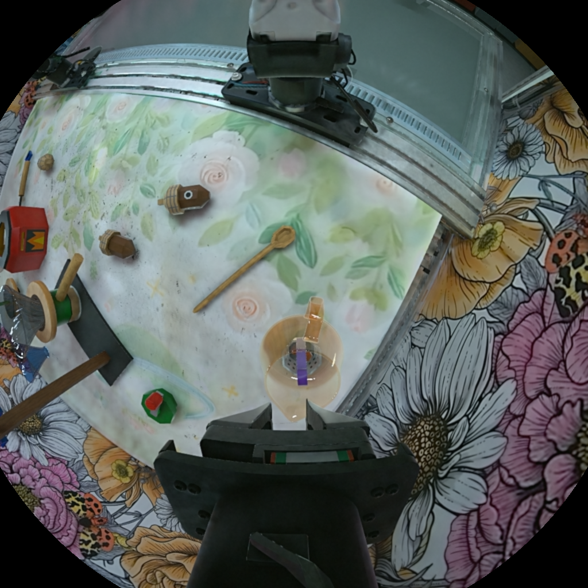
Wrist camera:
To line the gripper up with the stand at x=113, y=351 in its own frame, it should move 29.9 cm to the left and 1.5 cm down.
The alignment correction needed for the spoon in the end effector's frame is 1.6 cm to the left and 14.9 cm up.
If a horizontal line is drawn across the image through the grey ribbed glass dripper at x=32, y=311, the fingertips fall below it.
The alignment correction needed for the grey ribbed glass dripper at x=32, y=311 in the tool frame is 37.2 cm to the left and 6.2 cm up.
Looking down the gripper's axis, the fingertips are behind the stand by 14.2 cm.
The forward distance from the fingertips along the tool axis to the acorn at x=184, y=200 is 9.0 cm.
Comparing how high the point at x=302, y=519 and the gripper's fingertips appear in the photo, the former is lower.
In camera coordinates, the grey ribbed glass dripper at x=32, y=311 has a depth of 18.5 cm.
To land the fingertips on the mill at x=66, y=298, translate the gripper 37.6 cm to the left, 7.6 cm up and 10.2 cm forward.
